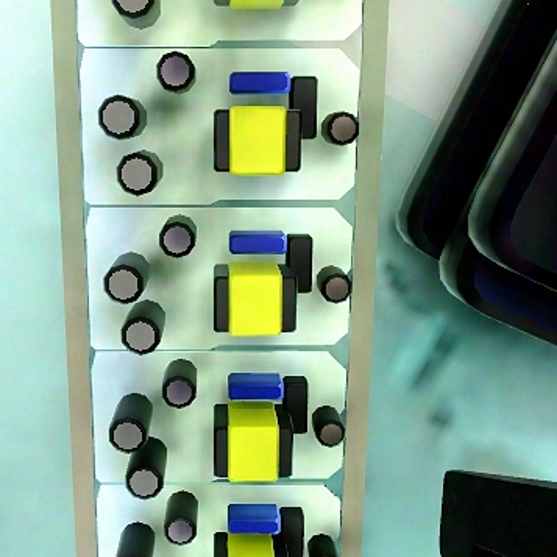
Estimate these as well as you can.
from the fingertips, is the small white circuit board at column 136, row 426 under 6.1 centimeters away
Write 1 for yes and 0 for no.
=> 1
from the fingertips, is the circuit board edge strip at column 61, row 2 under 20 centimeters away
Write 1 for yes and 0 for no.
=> 1
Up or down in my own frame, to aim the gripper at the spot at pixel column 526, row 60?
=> up
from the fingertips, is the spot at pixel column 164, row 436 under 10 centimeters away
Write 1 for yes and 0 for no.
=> 1
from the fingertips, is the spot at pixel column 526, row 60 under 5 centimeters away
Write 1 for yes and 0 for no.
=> 0
